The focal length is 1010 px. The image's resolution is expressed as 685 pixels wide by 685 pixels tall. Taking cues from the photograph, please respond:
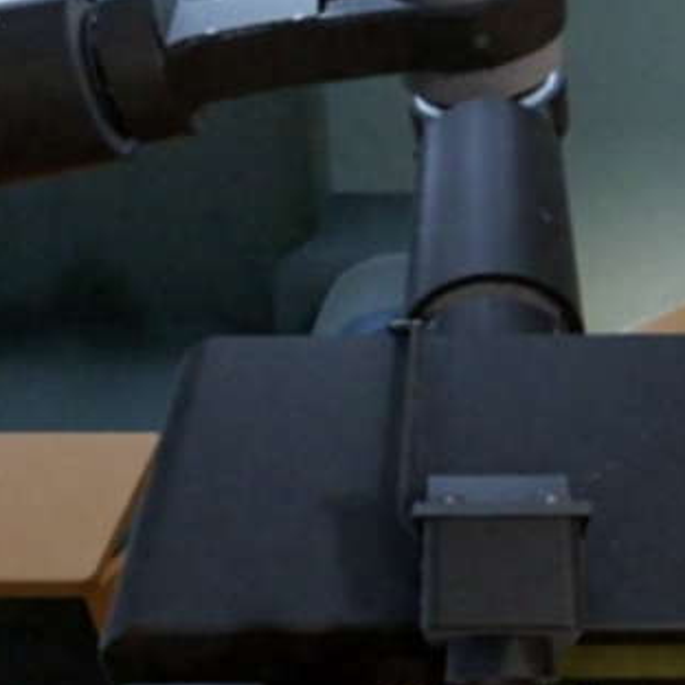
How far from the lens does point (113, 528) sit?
38.97 inches

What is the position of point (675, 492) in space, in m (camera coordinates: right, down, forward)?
(0.065, 0.029, 0.195)

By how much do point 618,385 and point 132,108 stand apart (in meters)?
0.182

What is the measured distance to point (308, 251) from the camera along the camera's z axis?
1568mm

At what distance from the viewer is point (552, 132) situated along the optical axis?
308 mm

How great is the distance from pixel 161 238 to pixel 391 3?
1314 millimetres

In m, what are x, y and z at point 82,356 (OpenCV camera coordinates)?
(-0.375, 0.015, 1.576)

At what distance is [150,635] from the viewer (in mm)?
189

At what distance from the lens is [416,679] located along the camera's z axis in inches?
7.56

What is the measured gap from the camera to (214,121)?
1481 millimetres

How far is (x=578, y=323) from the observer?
25.4cm

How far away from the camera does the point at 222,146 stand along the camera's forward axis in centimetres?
149.8

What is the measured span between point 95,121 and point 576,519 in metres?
0.223

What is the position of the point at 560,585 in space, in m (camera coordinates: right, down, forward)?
(0.033, 0.036, 0.151)

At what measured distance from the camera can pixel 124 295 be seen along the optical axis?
5.407ft

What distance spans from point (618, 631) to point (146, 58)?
0.220 meters

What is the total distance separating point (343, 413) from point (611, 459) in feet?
0.186

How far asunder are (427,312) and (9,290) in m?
1.509
